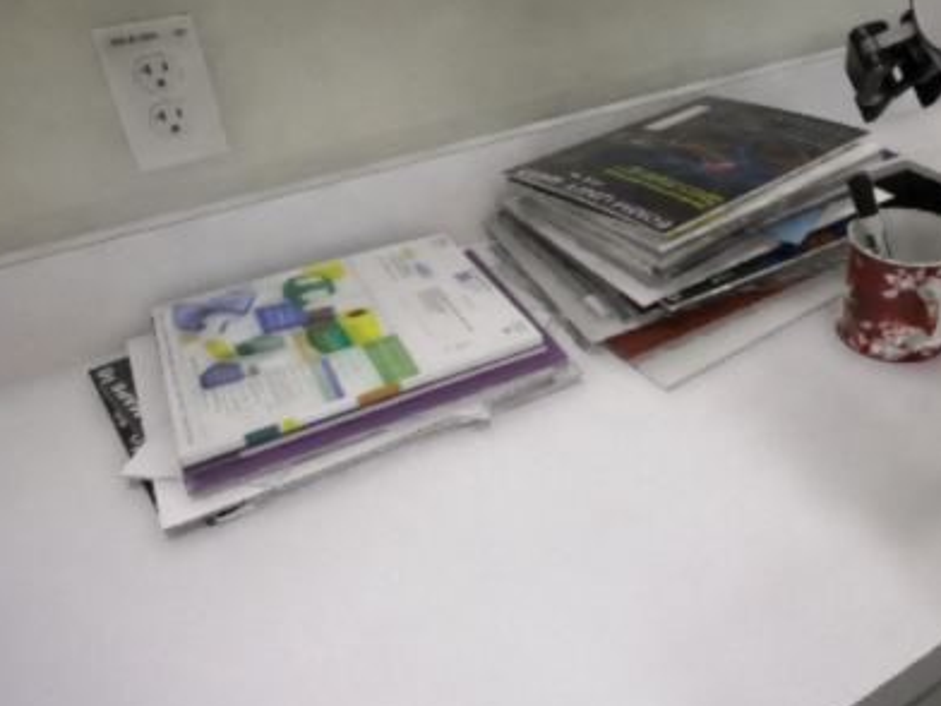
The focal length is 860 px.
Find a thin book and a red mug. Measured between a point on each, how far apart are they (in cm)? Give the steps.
Thin book: at (440, 306), depth ≈ 70.4 cm
Red mug: at (920, 315), depth ≈ 66.3 cm
Difference across the image ≈ 37.8 cm
Depth difference = 70.4 - 66.3 = 4.1 cm
Distance = √(difference across the image² + depth difference²) = √(37.8² + 4.1²) = 38.0 cm
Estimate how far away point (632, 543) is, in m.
0.539
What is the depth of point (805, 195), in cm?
77.4
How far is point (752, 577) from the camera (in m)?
0.514
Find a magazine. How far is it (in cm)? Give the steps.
Pixel: (330, 462)
Edge pixels: (285, 476), (554, 373)
Span in pixels = √((554 - 285)² + (476 - 373)²) = 288 px
Actual span ≈ 20.3 cm
Distance from the camera = focal length × actual span / span in pixels = 860 × 20.3 / 288 = 60.6 cm
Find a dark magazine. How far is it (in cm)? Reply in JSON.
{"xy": [733, 147], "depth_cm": 79.5}
